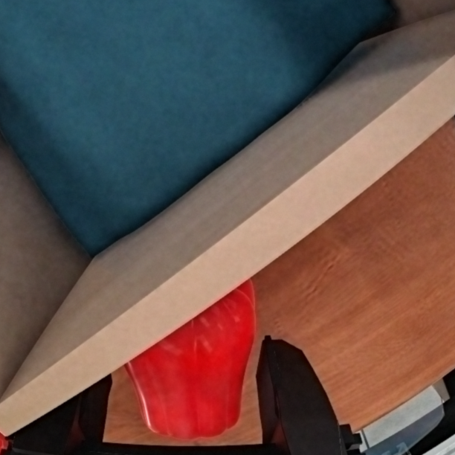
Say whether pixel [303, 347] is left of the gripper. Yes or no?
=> no
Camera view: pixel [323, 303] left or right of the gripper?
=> right
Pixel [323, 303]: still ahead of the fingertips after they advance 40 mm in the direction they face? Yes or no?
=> no
